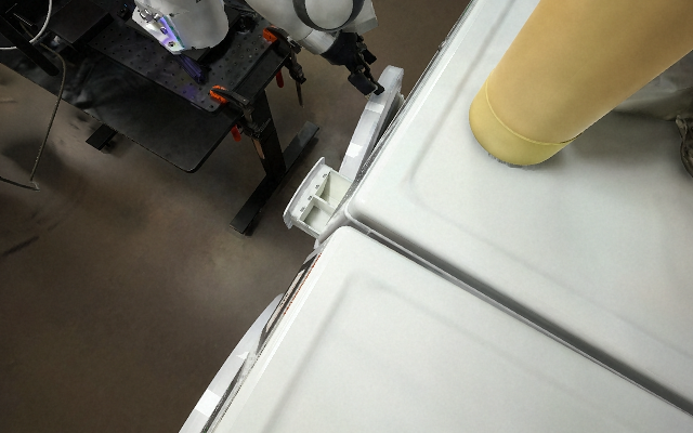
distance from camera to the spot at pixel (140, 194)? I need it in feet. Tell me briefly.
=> Approximately 4.7ft.
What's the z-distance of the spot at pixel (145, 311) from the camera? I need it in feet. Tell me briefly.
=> It's roughly 4.2ft from the lens.
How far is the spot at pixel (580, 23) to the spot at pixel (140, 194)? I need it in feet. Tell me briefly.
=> ~5.4ft
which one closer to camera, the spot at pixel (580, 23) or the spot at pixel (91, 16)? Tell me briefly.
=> the spot at pixel (580, 23)
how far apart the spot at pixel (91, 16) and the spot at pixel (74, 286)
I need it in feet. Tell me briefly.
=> Around 3.5ft.
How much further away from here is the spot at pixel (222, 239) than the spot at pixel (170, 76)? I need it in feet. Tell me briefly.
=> About 2.2ft further away.
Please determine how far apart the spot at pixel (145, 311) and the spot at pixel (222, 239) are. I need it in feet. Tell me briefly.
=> Roughly 1.3ft.
